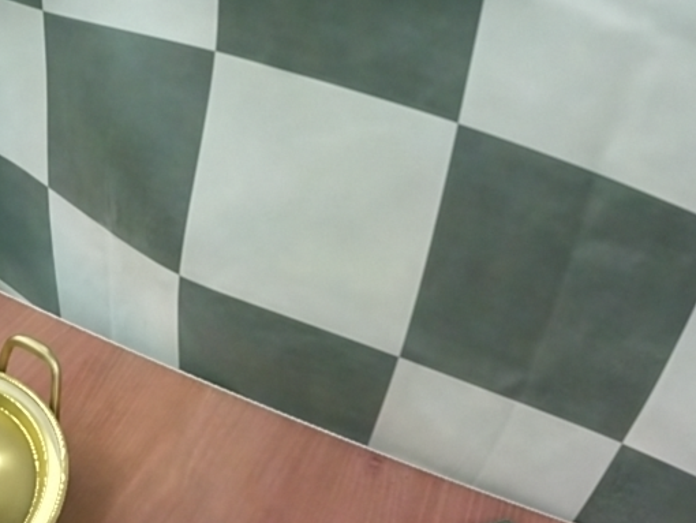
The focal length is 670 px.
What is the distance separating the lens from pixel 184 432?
0.44 metres

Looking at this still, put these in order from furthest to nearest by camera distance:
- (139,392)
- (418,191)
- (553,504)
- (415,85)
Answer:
1. (139,392)
2. (553,504)
3. (418,191)
4. (415,85)

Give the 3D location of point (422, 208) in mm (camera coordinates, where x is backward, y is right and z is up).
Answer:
(-377, 42, 30)

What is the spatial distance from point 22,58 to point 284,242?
274 mm

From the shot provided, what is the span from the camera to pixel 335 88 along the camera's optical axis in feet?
1.22

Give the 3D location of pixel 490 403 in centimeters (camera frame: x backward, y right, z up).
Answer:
(-41.0, 9.1, -8.8)

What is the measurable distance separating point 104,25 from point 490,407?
36.2 centimetres

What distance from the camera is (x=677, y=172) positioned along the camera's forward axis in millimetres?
310

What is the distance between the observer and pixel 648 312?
0.35m

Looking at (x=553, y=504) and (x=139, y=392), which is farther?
(x=139, y=392)

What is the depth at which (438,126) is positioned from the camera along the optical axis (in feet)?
1.17

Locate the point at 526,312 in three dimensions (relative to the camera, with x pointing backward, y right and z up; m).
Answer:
(-0.379, 0.103, -0.028)

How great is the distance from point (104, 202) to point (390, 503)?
11.70 inches

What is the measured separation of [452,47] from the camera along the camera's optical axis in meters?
0.34

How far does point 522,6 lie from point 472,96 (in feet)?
0.18

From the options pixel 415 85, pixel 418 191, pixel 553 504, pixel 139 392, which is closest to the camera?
pixel 415 85

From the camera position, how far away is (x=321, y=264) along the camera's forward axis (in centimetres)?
41.1

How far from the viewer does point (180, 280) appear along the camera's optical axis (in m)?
0.45

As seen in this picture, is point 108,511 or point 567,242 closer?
point 567,242

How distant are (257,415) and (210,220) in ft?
0.46

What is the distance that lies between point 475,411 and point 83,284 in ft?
1.09

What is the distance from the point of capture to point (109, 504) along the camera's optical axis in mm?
384

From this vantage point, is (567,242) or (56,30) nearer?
(567,242)
